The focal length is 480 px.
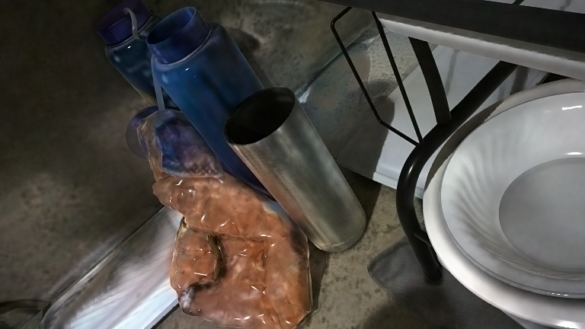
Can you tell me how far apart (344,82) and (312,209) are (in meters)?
0.33

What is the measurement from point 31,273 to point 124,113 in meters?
0.27

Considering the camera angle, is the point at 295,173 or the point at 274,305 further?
the point at 274,305

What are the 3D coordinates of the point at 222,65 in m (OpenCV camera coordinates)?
(-0.067, -0.094, 0.462)

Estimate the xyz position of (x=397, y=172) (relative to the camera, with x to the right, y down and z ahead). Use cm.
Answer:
(12.0, 0.9, 55.1)

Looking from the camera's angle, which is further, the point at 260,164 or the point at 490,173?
the point at 260,164

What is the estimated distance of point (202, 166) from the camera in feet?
1.72

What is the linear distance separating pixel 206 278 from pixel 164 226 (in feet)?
0.64

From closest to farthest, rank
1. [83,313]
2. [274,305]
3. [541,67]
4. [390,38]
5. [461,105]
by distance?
[541,67] < [461,105] < [274,305] < [83,313] < [390,38]

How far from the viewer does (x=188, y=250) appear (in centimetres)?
54.3

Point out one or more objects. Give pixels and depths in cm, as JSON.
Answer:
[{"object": "steel tumbler", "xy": [295, 145], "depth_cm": 44.1}, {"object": "dish rack", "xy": [487, 28], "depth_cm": 14.8}]

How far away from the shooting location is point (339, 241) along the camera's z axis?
530mm

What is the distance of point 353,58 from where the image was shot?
794 mm

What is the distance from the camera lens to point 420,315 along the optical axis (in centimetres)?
44.8

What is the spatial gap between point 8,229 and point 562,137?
2.228 feet

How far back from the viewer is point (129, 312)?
61.6 cm

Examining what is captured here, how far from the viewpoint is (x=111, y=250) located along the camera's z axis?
0.75 metres

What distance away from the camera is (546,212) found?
378 mm
